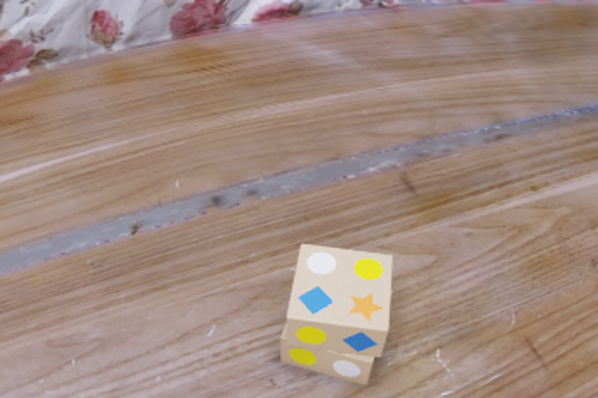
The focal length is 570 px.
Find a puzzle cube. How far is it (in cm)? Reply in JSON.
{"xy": [347, 321], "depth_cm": 27.0}
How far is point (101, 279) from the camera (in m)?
0.349
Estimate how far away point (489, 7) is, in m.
0.644
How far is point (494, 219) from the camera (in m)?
0.389
